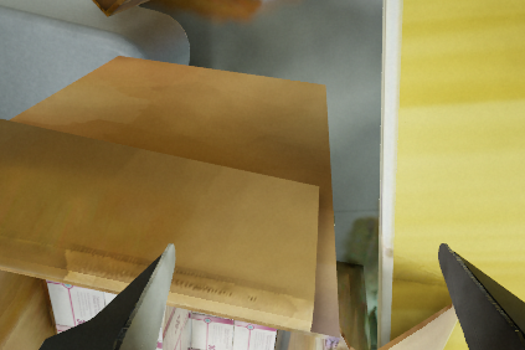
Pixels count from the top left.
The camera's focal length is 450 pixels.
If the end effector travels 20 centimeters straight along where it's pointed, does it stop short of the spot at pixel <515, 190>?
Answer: no
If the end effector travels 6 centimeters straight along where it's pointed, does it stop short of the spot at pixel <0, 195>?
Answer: yes
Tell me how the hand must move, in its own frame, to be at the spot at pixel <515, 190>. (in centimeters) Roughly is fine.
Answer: Go 11 centimeters to the right, 5 centimeters down and 11 centimeters forward.
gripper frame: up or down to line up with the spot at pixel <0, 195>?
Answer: Go down.
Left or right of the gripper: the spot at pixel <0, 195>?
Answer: Should be left.
